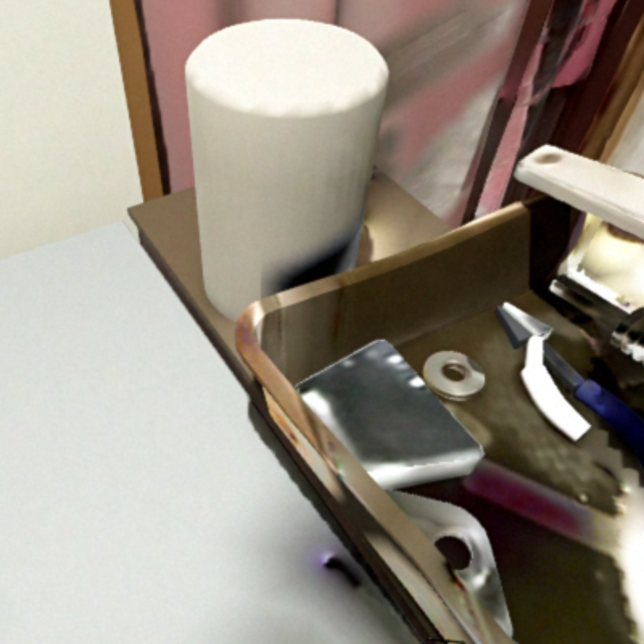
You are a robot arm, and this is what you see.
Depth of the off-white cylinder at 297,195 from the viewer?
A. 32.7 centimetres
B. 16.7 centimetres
A
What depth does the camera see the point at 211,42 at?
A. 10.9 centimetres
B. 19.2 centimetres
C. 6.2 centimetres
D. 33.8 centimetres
D
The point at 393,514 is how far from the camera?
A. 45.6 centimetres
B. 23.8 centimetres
B
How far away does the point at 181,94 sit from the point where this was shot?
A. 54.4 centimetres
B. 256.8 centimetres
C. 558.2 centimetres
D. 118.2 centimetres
A
